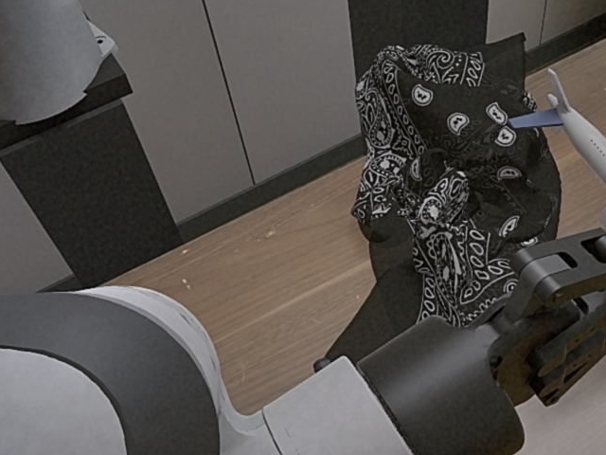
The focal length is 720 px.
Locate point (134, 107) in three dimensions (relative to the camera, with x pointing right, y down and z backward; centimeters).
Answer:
(-34.1, -24.3, -149.5)

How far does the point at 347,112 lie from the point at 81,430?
1.645m

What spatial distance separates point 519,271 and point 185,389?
15.1cm

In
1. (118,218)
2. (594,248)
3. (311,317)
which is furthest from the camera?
(118,218)

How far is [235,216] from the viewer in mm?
1835

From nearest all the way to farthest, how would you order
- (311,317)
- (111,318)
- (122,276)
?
(111,318), (311,317), (122,276)

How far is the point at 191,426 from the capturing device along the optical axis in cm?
22.5

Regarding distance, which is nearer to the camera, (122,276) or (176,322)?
(176,322)

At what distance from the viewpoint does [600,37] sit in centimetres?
209.8

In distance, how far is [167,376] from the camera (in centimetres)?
22.4

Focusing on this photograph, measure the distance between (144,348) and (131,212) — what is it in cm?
70.2

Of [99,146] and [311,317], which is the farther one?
[99,146]

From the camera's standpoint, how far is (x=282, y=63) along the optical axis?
1608 millimetres

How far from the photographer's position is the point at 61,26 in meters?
0.743

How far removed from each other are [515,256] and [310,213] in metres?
0.366

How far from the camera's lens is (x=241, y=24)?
149.0 cm

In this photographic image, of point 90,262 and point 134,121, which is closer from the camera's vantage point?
point 90,262

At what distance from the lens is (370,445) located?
0.296 meters

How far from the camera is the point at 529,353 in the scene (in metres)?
0.322

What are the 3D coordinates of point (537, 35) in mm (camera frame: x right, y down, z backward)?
(646, -529, -1976)

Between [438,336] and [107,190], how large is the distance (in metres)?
0.622

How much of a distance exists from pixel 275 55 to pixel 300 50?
0.063 metres

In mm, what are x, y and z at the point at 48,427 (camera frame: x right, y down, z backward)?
(-70, 55, -203)
